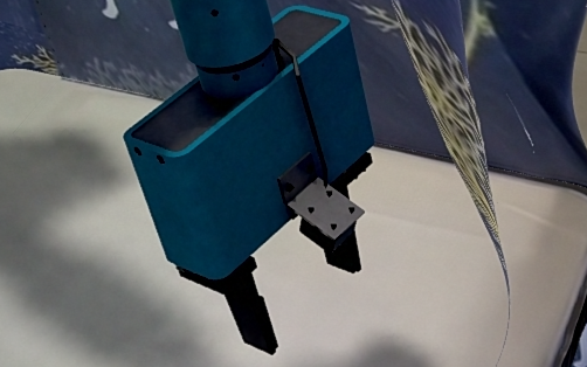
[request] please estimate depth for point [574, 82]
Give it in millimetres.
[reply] Approx. 2575 mm.
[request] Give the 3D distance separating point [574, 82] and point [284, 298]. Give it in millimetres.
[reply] Approx. 1694 mm.
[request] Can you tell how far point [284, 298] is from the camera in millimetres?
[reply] Approx. 1002 mm.
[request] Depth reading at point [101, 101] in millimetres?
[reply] Approx. 1228 mm.
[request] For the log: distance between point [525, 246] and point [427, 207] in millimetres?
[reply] Approx. 91 mm.
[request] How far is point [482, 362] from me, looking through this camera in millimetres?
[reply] Approx. 940 mm.
